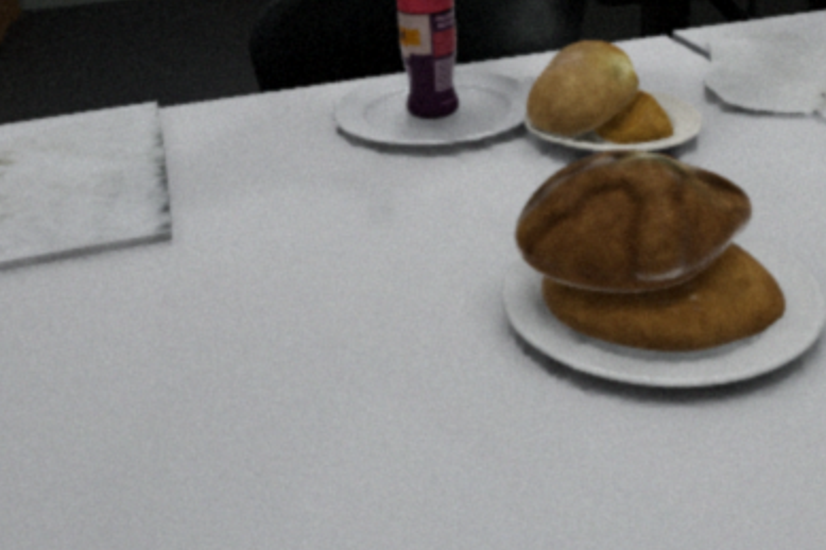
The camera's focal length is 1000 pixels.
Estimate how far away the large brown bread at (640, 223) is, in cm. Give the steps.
Real size ≈ 11.8 cm
Edges: (524, 204), (734, 239)
Size in the image = sqrt((734 - 524)^2 + (239 - 204)^2) = 213 px
Depth = focal length * real size / size in the image = 1000 * 11.8 / 213 = 55.4 cm
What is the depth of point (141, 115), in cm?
93.2
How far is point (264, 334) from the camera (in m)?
0.593
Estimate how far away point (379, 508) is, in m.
0.455
